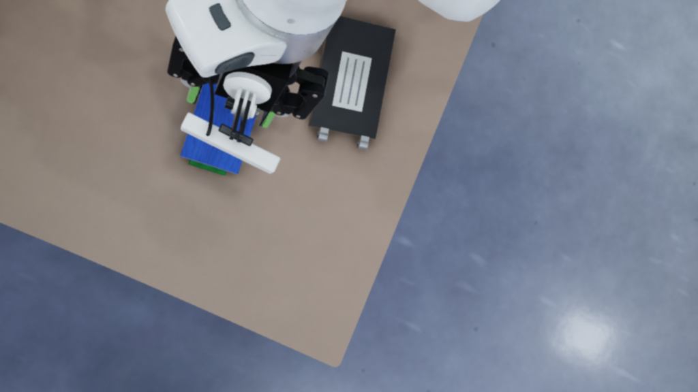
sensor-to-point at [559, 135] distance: 193.7 centimetres
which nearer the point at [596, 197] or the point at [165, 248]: The point at [165, 248]
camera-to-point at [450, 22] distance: 92.9 centimetres
